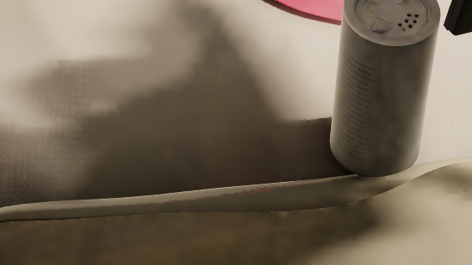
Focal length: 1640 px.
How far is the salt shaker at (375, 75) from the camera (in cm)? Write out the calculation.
Physical span ~ 4.0 cm
Edges: (336, 72), (429, 81)
Apparent span = sqrt((429 - 336)**2 + (81 - 72)**2) = 93 px
Depth = focal length * physical span / apparent span = 1640 * 4.0 / 93 = 70.5 cm
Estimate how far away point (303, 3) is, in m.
0.802
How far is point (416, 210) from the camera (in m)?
0.705
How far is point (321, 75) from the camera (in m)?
0.777
